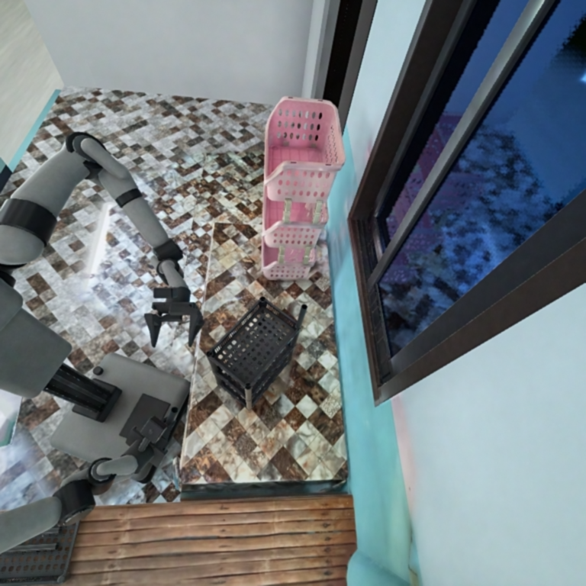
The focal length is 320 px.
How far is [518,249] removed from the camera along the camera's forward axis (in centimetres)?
45.4

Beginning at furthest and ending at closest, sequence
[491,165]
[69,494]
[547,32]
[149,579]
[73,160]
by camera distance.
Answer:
[149,579] > [73,160] > [69,494] > [491,165] > [547,32]

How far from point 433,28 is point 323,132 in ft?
1.670

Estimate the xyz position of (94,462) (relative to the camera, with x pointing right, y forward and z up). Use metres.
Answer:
(-0.419, 0.678, -0.357)

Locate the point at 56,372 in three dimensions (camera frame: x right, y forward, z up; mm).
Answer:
(-806, 1094, -272)

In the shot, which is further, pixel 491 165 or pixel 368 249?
pixel 368 249

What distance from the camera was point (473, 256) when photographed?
56.5 cm

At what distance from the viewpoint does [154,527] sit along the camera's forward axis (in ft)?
3.304

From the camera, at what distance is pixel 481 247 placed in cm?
54.6

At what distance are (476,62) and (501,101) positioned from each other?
20.4cm

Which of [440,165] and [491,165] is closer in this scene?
[491,165]

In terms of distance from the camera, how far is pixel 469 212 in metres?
0.579

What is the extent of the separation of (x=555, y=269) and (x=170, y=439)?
66.60 inches

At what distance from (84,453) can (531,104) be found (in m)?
1.861

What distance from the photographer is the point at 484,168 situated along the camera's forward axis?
54.4 centimetres

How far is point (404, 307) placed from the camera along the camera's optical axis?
2.719 ft

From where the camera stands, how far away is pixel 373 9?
1081 mm
